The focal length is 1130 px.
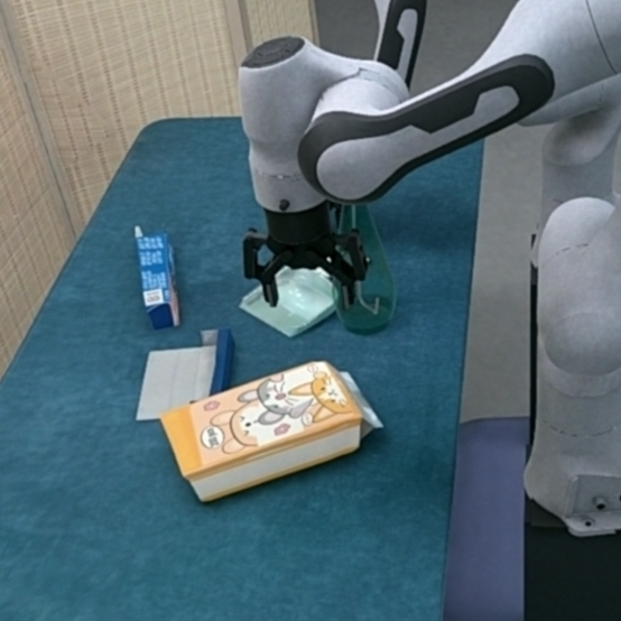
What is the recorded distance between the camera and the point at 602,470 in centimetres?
139.9

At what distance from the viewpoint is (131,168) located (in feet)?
7.485

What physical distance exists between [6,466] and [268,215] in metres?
0.648

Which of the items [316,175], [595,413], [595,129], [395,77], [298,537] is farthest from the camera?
[595,129]

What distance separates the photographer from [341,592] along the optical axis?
4.637 ft

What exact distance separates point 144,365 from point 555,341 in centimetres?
79.5

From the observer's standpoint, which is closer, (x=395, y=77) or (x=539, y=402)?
(x=395, y=77)

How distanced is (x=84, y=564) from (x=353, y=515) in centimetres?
36.5

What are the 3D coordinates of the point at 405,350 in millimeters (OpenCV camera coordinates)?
(147, 62, 1754)

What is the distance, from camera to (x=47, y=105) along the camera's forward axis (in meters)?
2.389

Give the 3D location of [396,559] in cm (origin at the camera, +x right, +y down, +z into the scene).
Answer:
(11.0, 32.0, 144.3)

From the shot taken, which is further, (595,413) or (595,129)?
(595,129)

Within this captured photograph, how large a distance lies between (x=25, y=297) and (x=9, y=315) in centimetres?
6.2

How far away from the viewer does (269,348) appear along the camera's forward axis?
1.797 meters

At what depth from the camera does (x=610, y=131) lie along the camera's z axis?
1.687m

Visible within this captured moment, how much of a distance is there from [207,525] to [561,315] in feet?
1.943

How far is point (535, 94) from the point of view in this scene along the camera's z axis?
41.84 inches

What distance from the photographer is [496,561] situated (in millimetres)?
1897

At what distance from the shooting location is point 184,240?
6.760 feet

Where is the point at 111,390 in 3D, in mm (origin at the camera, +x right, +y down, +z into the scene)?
(-312, 126, 1763)

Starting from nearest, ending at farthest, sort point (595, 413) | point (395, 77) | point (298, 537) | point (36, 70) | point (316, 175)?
point (316, 175)
point (395, 77)
point (595, 413)
point (298, 537)
point (36, 70)

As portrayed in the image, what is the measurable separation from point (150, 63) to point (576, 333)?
1.501 meters

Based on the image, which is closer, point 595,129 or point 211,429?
point 211,429
